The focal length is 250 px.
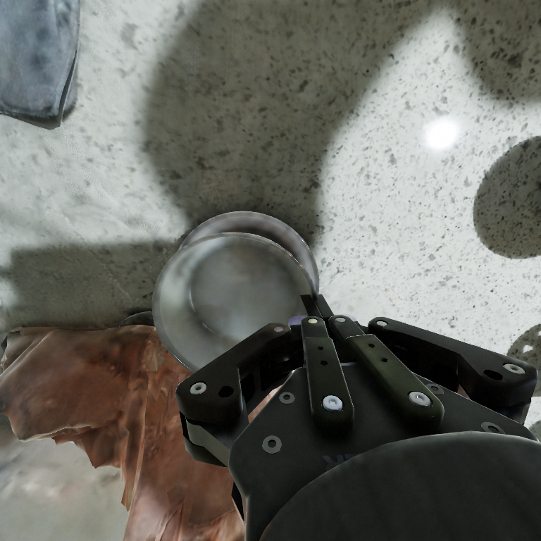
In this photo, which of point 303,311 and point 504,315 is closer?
point 303,311

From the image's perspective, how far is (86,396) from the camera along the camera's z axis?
217 mm

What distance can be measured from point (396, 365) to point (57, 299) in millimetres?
317

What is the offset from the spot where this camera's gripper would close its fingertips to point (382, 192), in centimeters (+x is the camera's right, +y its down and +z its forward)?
(7.3, -9.7, 5.2)

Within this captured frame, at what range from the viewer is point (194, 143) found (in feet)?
0.71

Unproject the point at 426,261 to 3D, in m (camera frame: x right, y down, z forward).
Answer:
(0.152, -0.009, 0.242)

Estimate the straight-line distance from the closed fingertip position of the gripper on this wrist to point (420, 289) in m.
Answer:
0.15

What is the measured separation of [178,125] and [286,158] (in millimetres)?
96

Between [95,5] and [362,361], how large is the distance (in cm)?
30.7

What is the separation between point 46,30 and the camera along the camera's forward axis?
0.627ft

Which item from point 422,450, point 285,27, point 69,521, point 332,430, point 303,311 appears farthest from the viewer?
point 69,521

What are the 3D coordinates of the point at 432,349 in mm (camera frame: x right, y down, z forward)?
(67, 33, 103)

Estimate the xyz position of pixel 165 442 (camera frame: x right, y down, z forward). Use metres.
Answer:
(-0.081, 0.132, 0.191)

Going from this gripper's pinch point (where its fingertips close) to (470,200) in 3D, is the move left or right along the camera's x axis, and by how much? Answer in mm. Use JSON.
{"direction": "right", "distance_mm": 154}

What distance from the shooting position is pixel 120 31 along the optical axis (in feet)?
0.64

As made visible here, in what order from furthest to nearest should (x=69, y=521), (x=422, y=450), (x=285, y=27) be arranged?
(x=69, y=521)
(x=285, y=27)
(x=422, y=450)

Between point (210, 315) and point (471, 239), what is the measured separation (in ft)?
0.83

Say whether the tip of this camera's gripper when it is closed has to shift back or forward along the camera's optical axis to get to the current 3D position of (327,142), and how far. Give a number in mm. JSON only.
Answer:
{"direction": "forward", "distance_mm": 41}

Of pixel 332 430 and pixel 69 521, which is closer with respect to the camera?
pixel 332 430

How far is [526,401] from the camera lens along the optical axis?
8.5cm

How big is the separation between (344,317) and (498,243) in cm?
21.5

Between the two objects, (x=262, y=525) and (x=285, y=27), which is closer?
(x=262, y=525)

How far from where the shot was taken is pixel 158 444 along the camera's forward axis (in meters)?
0.19

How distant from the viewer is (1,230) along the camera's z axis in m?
0.24

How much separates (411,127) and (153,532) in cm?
34.7

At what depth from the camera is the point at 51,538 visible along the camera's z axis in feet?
0.77

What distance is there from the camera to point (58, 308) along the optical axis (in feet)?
0.86
